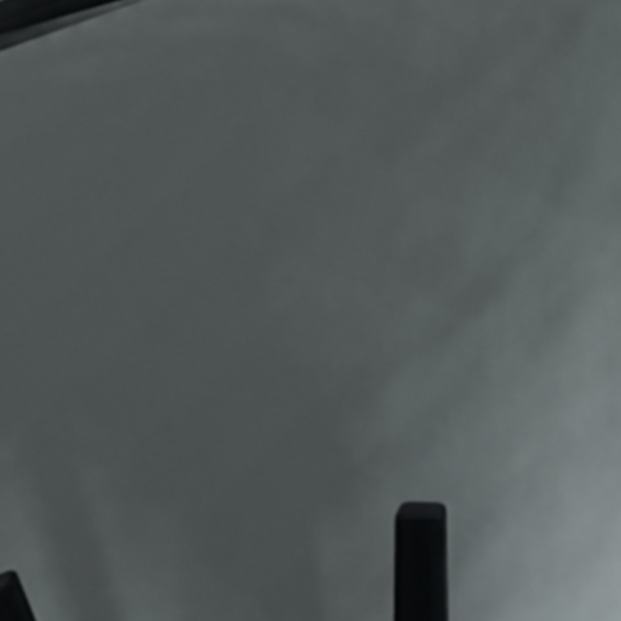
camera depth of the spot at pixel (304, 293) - 0.27m.
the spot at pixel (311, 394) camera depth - 0.26m.
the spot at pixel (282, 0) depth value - 0.28m.
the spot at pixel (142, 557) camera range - 0.26m.
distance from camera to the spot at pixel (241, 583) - 0.26m.
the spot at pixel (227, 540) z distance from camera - 0.26m.
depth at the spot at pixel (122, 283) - 0.27m.
